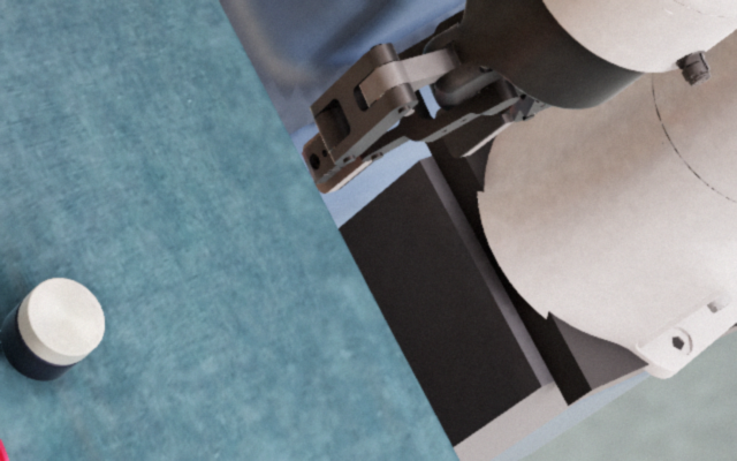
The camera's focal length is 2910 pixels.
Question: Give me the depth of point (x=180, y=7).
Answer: 1.53 metres.

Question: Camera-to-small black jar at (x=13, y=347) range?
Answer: 1.38 metres.

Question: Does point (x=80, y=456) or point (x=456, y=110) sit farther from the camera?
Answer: Point (x=80, y=456).

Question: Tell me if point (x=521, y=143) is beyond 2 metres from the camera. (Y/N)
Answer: N.

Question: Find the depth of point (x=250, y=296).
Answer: 1.48 metres.

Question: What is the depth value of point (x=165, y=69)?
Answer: 1.51 metres.

